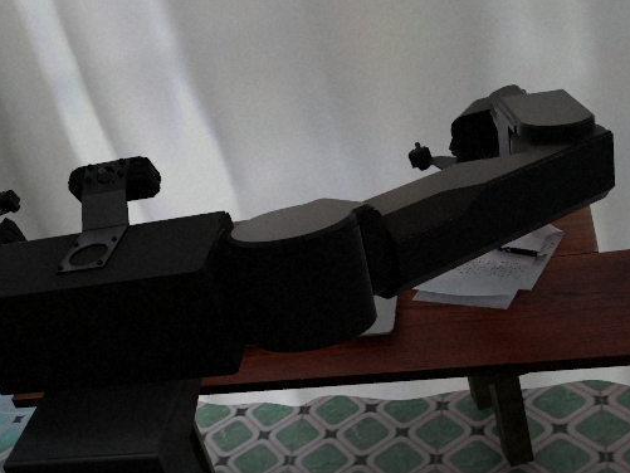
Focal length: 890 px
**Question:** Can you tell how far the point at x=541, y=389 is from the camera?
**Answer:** Maybe 1.90 meters.

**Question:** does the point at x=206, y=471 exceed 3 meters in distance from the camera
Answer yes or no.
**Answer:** no

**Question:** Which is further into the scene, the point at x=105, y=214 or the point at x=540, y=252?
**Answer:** The point at x=540, y=252, I'd say.

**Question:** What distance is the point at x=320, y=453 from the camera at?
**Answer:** Somewhere near 1.88 meters.

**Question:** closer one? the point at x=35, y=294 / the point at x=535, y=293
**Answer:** The point at x=35, y=294 is nearer.

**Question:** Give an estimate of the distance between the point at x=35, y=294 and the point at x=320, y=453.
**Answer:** I get 1.17 meters.

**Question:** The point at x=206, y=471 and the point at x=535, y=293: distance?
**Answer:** About 0.83 meters, straight-line.

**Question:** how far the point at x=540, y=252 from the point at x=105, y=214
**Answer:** It comes to 0.78 meters.

